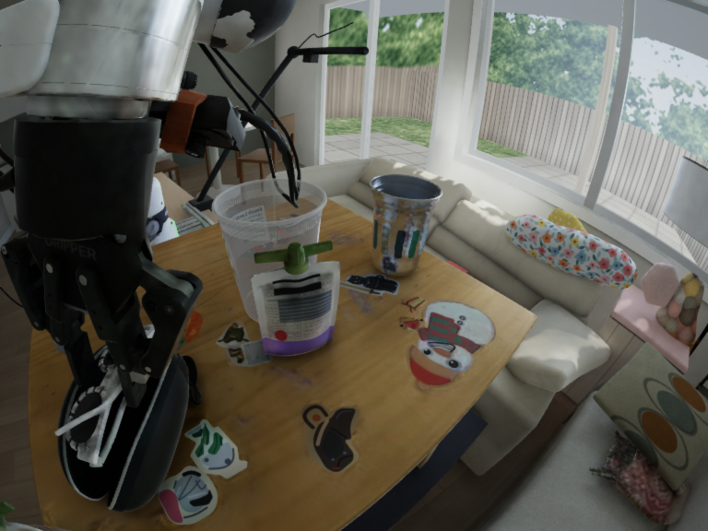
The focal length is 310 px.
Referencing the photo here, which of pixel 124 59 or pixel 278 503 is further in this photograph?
pixel 278 503

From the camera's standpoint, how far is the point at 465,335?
349 millimetres

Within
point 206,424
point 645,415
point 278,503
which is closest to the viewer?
point 278,503

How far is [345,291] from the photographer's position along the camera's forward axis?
404 mm

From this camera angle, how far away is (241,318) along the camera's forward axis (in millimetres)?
350

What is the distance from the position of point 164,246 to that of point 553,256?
1389 millimetres

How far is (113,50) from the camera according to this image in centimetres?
6.3

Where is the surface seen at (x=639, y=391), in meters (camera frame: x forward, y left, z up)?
(0.653, -0.923, -0.407)

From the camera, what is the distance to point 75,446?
111 millimetres

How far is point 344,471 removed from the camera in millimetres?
214

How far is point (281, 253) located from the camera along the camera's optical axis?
23.9 cm

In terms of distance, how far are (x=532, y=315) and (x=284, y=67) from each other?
1054mm

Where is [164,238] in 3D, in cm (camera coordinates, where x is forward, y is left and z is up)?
(77.5, 53.8, 7.7)

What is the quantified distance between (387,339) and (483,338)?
0.117 meters

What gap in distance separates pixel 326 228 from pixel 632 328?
128.5cm

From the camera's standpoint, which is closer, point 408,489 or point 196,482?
point 196,482

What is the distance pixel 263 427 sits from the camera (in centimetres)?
24.1
